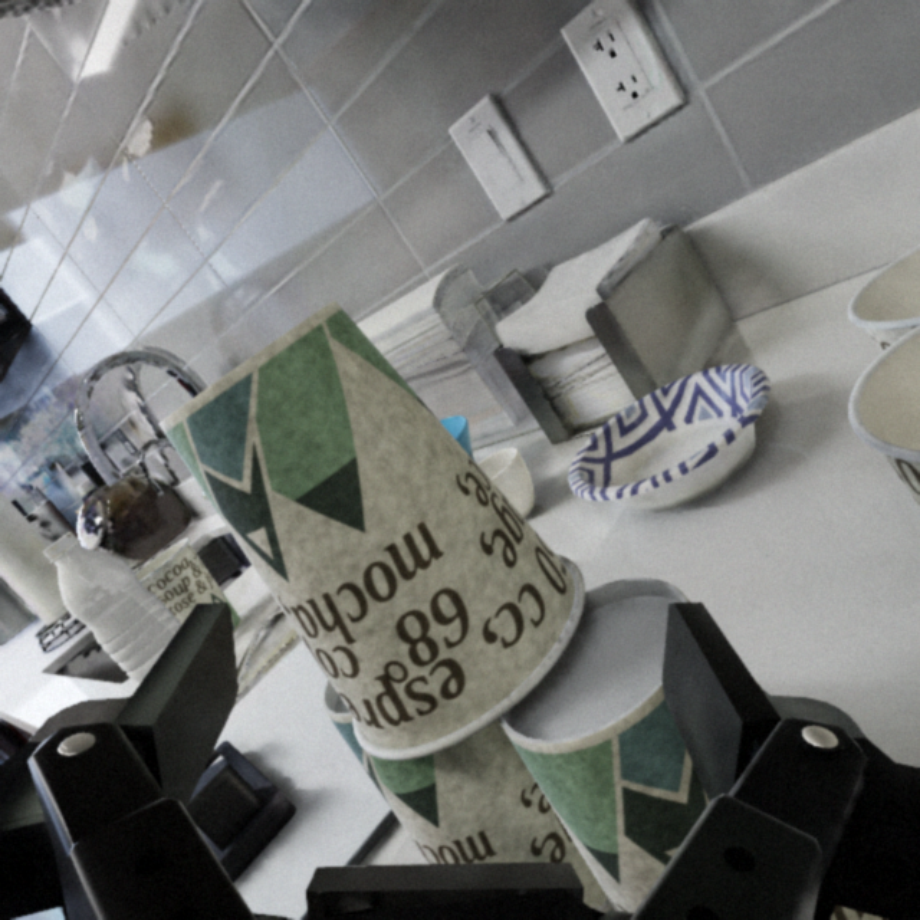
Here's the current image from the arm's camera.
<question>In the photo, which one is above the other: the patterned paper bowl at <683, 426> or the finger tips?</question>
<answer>the patterned paper bowl at <683, 426></answer>
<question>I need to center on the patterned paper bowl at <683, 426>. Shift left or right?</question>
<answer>right</answer>
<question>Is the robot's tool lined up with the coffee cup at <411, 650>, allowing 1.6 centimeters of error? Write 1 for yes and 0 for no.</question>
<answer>0</answer>
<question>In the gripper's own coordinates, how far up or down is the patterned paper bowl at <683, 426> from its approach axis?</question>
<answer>down 6.8 centimeters</answer>
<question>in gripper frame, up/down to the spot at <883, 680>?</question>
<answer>down 8.5 centimeters</answer>
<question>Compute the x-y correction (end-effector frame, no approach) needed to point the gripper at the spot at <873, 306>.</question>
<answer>right 17.0 centimeters, then up 4.8 centimeters</answer>
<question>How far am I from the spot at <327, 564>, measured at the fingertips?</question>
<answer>4.7 centimeters</answer>
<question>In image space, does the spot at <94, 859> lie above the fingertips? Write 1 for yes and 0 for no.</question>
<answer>0</answer>
